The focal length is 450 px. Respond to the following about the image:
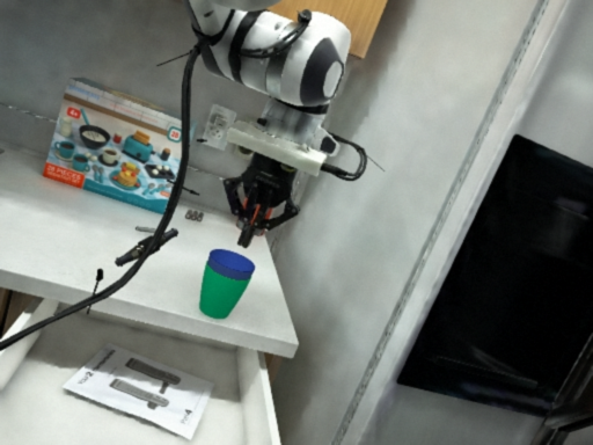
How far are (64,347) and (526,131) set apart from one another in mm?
790

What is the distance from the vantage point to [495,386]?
2.158ft

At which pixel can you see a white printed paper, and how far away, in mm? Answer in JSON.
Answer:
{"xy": [140, 376], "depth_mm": 782}

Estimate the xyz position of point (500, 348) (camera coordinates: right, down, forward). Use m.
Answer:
(0.289, 0.178, 0.641)

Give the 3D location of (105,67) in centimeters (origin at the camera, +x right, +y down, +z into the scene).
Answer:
(-49.0, -39.8, 116.5)

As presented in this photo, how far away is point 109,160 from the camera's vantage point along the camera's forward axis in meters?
1.061

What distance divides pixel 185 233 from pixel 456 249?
666 millimetres

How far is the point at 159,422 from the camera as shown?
691 millimetres

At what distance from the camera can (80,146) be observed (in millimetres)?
1044

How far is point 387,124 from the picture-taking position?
88.2 cm

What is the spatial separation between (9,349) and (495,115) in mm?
721

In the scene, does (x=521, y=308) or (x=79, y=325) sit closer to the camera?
(x=521, y=308)

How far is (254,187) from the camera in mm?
691

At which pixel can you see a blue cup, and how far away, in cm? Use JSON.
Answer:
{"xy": [231, 270], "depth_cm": 70.0}

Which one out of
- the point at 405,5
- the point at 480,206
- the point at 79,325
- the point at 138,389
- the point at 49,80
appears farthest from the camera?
the point at 49,80

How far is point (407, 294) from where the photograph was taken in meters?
0.649

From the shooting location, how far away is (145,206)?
1.105 metres

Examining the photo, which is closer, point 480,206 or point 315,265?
point 480,206

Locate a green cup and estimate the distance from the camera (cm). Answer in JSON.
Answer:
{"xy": [219, 303], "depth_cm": 72.0}

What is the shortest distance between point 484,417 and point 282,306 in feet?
1.285
